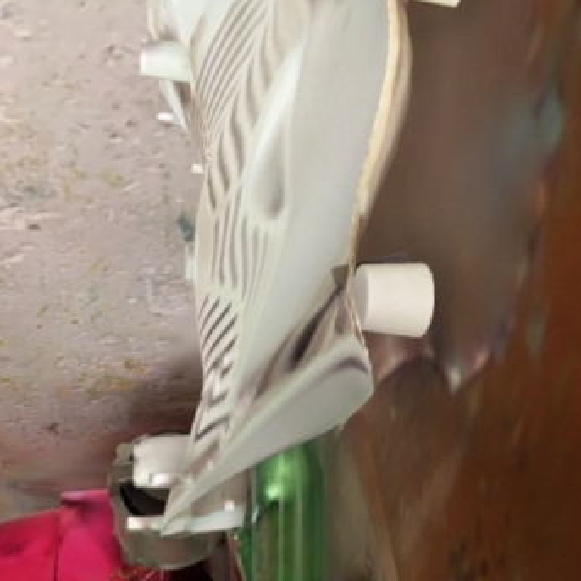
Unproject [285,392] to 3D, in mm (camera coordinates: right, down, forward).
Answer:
(-1, 30, 234)

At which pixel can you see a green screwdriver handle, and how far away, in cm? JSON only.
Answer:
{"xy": [282, 561], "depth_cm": 34.7}

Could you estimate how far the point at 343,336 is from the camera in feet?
0.678

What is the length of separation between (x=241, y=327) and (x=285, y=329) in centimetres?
3.9

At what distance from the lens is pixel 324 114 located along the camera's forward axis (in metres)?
0.255

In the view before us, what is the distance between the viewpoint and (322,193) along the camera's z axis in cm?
24.4

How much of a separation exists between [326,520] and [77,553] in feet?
1.901

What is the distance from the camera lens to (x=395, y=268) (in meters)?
0.195

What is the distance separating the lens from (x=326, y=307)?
8.55 inches

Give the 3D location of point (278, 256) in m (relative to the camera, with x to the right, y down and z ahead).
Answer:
(-0.004, -0.010, 0.262)

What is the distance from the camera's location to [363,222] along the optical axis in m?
0.196

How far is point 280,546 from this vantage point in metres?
0.347

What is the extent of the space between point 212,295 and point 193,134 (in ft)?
0.403

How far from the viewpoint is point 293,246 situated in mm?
252

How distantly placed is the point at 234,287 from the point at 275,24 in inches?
3.77
